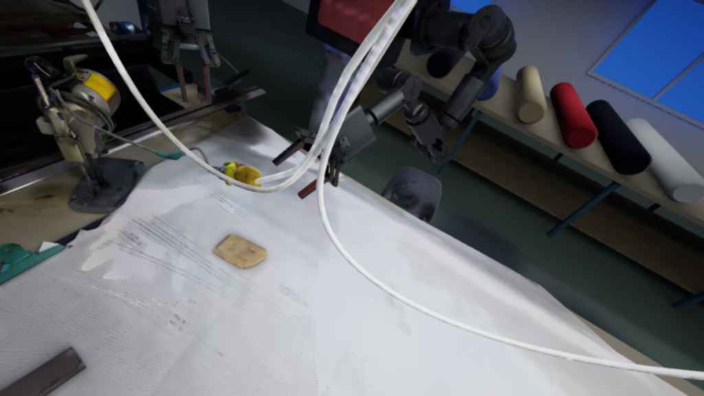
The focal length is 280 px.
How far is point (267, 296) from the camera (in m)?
0.74
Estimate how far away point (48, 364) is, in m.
0.52
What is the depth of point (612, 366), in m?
0.40
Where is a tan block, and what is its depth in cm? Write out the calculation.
Location: (241, 256)
Endpoints: (220, 242), (261, 262)
Apparent size = sqrt((261 - 220)**2 + (262 - 242)**2) = 46 px
True size ~ 12.7 cm
Distance from the camera = focal length * true size / apparent size = 280 * 12.7 / 46 = 77.3 cm
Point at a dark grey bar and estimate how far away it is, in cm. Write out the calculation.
Location: (56, 369)
Endpoints: (35, 368), (50, 392)
Apparent size = sqrt((50 - 35)**2 + (392 - 368)**2) = 28 px
True size ~ 5.1 cm
Distance from the camera = focal length * true size / apparent size = 280 * 5.1 / 28 = 51.0 cm
